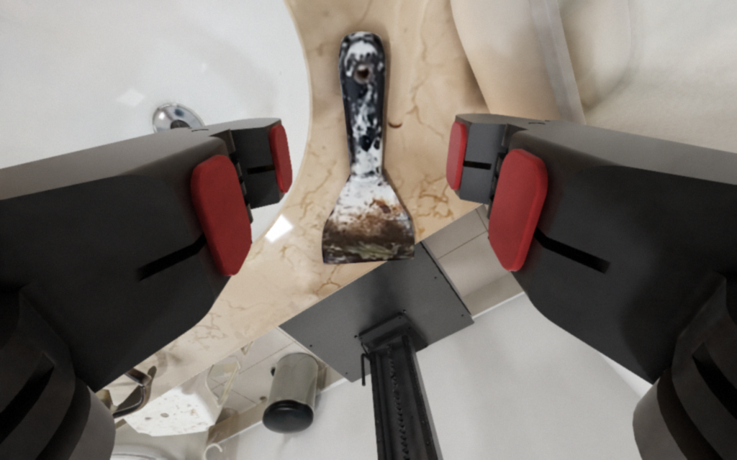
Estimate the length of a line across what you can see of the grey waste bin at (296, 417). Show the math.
Real span ≈ 23.6 cm
Opposite edges: (270, 390), (315, 396)
Span in pixels = sqrt((315 - 270)^2 + (396 - 390)^2) = 45 px
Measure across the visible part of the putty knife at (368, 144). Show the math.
Real span ≈ 19.6 cm
Opposite edges: (368, 31), (368, 262)
Span in pixels = 262 - 31 = 231 px
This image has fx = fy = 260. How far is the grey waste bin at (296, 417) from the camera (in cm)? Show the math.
Distance from the camera = focal length * real span / span in pixels = 260 * 23.6 / 45 = 136.4 cm
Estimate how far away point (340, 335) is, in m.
0.860
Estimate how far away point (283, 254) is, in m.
0.271
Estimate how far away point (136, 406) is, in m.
0.318
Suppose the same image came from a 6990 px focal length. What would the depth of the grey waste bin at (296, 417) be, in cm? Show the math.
Distance from the camera = focal length * real span / span in pixels = 6990 * 23.6 / 45 = 3665.9 cm
